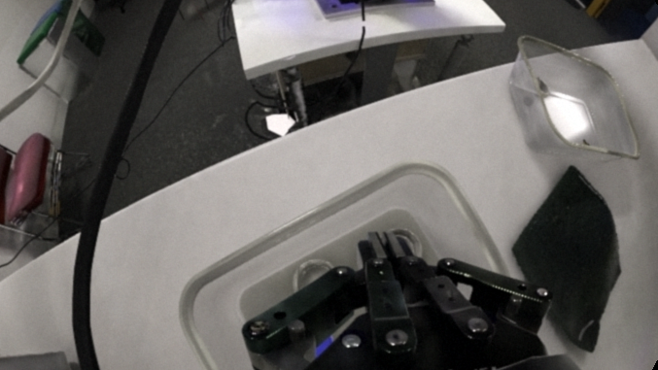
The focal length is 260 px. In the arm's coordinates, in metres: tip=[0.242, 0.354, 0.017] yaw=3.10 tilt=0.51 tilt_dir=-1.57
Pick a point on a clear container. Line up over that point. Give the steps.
Clear container: pixel (610, 133)
Going straight down, the gripper lands at: (378, 245)
Offset right in the image ≈ 0.299 m
Offset up in the image ≈ 0.086 m
Image right, in the arm's axes = (cos(yaw), sin(yaw)) = (cos(3.10), sin(3.10)) = (-0.999, 0.042)
Image up, in the arm's axes = (-sin(yaw), cos(yaw)) = (-0.042, -0.999)
Move = offset right × image right + offset up × image up = 0.299 × (-0.999, 0.042) + 0.086 × (-0.042, -0.999) = (-0.302, -0.073) m
New position = tip + move = (0.242, 0.354) + (-0.302, -0.073) = (-0.060, 0.281) m
Distance to move = √((-0.302)² + (-0.073)²) = 0.311 m
Lined up before the move (within 0.02 m)? 0.311 ≥ 0.02, so no
